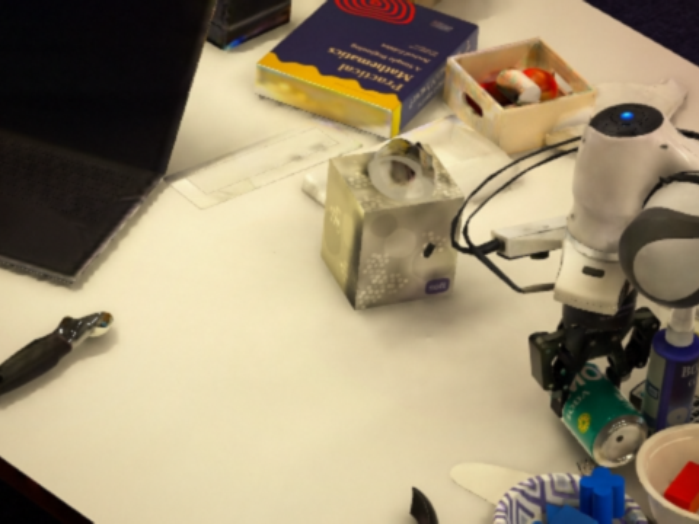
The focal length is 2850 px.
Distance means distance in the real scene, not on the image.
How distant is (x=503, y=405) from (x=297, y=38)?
673mm

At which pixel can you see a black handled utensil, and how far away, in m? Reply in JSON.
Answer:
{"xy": [28, 361], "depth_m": 2.915}

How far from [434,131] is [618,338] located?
0.54 m

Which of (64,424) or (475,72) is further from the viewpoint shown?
(475,72)

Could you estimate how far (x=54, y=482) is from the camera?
280.3 cm

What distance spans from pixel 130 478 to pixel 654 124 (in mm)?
623

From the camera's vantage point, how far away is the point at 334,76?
11.052 ft

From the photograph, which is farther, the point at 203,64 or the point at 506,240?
the point at 203,64

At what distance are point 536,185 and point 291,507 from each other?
65.5 centimetres

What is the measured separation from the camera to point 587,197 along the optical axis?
273.9 centimetres

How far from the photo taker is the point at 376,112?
3.33 metres

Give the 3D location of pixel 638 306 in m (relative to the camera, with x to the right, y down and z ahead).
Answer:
(0.316, 0.049, 3.116)

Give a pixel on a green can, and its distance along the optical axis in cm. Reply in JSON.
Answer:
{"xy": [612, 435], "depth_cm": 285.3}

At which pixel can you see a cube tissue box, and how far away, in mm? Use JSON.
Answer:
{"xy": [386, 249], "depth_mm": 3035}

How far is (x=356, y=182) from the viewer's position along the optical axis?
3.04 metres

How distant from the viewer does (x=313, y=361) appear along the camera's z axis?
2992mm

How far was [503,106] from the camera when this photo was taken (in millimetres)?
3359

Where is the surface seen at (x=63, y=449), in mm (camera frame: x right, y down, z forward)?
(-286, 187, 2846)

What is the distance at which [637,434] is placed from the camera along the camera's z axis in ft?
9.39
